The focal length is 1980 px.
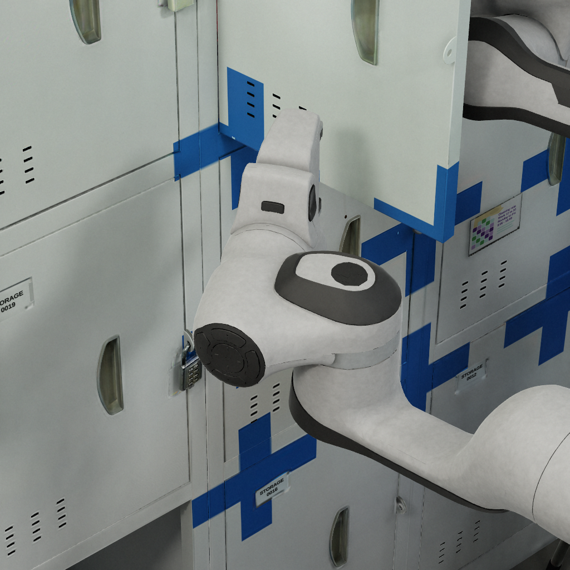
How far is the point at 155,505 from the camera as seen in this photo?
7.775 ft

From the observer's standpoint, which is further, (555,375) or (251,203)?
(555,375)

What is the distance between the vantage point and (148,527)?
102.98 inches

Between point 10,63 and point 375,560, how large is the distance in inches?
45.06

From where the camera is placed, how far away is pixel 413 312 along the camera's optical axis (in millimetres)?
2517

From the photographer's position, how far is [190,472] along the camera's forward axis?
238.3 cm

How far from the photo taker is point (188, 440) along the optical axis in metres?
2.351

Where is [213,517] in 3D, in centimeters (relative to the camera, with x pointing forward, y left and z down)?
(246.1, 8.9, 28.9)

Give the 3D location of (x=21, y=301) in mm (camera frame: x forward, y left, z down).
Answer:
(2045, 271, 18)

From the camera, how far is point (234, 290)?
1.722 metres

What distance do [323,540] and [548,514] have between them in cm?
109.9

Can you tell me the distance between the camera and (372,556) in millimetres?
2758

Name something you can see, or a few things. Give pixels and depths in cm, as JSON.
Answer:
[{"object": "combination padlock", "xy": [193, 371], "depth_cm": 226.5}, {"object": "card", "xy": [502, 225], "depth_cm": 254.2}]

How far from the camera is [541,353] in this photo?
9.103ft

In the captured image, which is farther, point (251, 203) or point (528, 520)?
point (528, 520)

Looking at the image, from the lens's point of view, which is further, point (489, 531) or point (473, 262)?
point (489, 531)

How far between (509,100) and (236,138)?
1.061ft

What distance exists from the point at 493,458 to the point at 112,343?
69.0cm
